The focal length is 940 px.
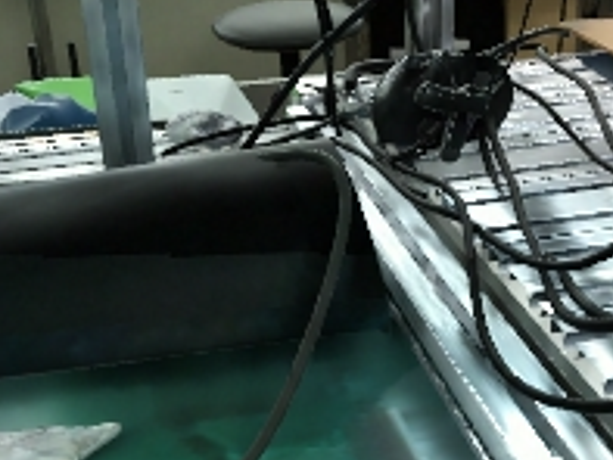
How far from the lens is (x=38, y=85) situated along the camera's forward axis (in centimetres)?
144.8

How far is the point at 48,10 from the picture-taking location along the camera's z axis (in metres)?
2.143

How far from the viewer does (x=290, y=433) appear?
447 millimetres

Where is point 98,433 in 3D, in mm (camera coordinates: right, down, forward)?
(-97, 96, 444)

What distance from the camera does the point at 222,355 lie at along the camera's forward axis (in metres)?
0.512

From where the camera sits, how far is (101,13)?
51.5cm

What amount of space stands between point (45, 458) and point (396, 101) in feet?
1.170

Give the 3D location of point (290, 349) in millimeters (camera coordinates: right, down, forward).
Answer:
(-8, 65, 514)

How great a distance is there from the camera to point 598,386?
417 mm

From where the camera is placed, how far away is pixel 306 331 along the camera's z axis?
44.2 centimetres

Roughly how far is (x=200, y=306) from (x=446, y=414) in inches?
5.11

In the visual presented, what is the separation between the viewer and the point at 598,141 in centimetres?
66.6

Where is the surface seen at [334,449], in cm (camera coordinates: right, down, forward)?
(1.3, 10.2, 43.5)

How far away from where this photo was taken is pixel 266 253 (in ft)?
1.550

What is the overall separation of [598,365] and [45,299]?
25.7cm

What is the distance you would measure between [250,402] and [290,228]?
90 mm
